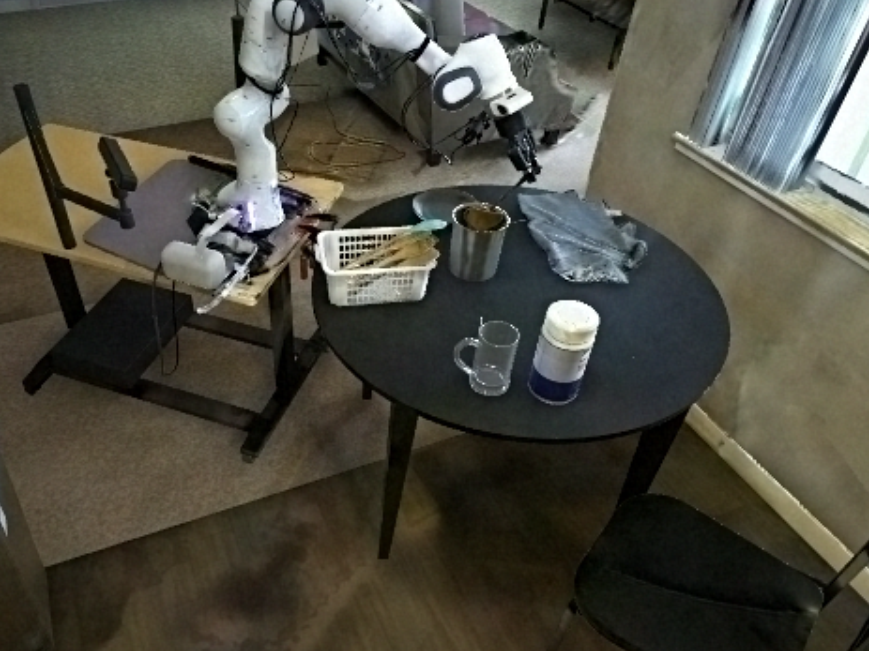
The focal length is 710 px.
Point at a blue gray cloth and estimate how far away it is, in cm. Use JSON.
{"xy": [577, 224], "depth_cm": 207.7}
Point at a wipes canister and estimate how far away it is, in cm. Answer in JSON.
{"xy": [556, 368], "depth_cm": 150.8}
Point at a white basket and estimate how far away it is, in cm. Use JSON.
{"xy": [396, 291], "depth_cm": 186.8}
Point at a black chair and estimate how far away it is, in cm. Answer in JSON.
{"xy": [755, 610], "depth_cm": 158.4}
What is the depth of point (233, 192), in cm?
202.1
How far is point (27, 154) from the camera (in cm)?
246.8
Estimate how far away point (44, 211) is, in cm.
220.4
